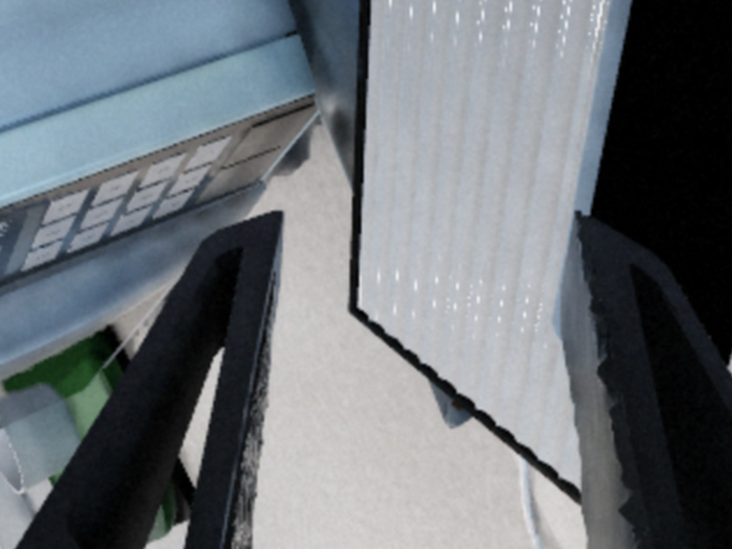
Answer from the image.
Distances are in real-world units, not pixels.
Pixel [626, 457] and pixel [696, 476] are 18 millimeters apart.
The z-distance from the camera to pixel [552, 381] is 183 millimeters.
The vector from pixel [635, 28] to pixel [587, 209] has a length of 85 millimeters.
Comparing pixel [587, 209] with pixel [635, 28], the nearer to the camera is pixel [587, 209].
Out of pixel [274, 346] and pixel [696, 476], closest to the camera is pixel [696, 476].
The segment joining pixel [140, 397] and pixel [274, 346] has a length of 523 millimeters.
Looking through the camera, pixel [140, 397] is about 94 millimeters away.
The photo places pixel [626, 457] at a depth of 86 millimeters.
